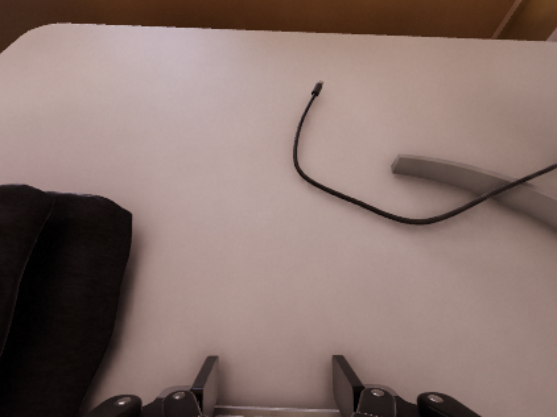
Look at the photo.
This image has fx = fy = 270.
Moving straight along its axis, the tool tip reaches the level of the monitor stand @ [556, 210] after 2.8 centimetres.
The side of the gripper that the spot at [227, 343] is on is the left.
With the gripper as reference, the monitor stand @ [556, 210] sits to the right.
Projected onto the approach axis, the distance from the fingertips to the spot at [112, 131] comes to 8.1 centimetres.
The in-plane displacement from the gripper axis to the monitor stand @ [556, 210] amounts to 19.8 centimetres to the right and 9.4 centimetres up.
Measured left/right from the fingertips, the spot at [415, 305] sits 8.8 centimetres to the right.
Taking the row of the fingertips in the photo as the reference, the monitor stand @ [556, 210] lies above it.
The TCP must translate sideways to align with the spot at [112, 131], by 14.8 centimetres to the left.
